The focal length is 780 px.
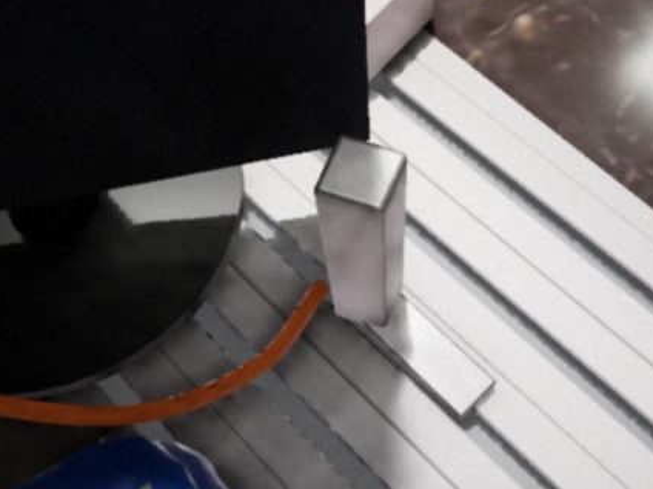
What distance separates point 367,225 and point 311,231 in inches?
4.08

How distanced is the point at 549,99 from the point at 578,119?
16 mm

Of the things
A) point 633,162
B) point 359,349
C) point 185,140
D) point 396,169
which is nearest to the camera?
point 396,169

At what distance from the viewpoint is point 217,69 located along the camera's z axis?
221 millimetres

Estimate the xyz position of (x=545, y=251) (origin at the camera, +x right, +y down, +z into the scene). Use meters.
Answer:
(0.091, 0.003, 0.318)

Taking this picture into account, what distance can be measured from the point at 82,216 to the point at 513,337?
17.7 cm

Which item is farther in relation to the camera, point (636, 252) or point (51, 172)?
point (636, 252)

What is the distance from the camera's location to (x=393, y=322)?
0.303 metres

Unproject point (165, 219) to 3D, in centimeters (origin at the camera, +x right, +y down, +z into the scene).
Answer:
(-6.6, -1.0, 32.3)

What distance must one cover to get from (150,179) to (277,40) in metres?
0.086

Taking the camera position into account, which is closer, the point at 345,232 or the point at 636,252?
the point at 345,232

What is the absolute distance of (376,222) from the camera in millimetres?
223

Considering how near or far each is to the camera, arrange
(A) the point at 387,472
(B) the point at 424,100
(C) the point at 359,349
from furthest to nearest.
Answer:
(B) the point at 424,100
(C) the point at 359,349
(A) the point at 387,472

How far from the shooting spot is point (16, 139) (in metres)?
0.226

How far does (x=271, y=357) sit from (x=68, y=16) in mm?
145

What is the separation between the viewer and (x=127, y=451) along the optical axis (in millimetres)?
251

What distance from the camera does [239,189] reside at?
1.087ft

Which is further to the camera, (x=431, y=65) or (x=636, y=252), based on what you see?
(x=431, y=65)

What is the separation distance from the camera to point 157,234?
320 millimetres

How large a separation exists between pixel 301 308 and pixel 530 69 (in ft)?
0.526

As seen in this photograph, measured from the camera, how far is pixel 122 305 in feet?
1.014

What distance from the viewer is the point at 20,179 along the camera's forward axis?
25.8 cm

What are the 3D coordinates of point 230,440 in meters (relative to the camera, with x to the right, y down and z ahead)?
(-0.036, 0.073, 0.293)
